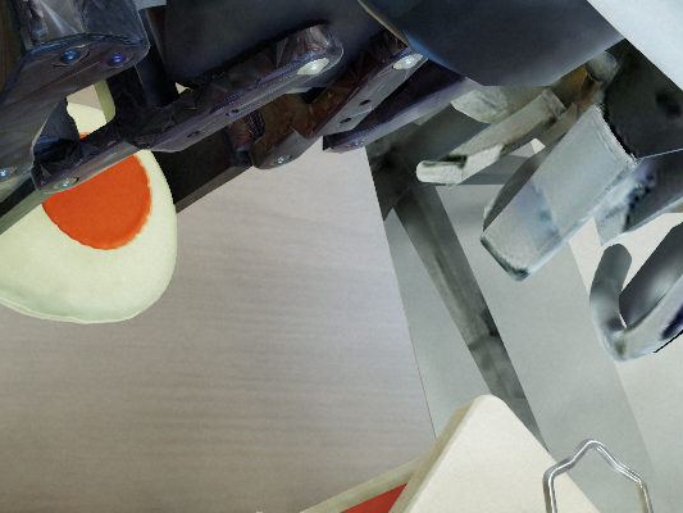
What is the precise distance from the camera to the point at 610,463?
1.104 feet

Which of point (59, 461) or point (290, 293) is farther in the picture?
point (290, 293)

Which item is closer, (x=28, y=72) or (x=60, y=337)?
(x=28, y=72)

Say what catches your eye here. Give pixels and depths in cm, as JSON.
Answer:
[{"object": "silver pot", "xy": [556, 472], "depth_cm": 32.2}]

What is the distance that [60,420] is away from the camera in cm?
40.7

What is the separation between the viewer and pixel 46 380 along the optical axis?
40.9cm

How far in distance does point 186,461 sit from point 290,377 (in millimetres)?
54

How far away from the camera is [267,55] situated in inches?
9.67

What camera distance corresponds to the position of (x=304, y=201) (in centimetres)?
50.5

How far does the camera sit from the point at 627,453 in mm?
1747

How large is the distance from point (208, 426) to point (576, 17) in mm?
254

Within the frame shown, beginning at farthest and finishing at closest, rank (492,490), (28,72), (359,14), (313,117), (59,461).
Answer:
(59,461) > (492,490) > (313,117) > (359,14) > (28,72)

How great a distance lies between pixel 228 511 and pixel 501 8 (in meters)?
0.253

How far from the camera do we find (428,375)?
1577 mm

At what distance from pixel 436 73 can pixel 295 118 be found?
36mm

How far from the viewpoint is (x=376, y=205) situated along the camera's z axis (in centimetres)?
52.8

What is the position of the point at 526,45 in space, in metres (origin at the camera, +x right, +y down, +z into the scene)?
(0.028, -0.032, 0.219)

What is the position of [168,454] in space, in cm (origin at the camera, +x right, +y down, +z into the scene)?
(-5.1, 5.9, 42.6)
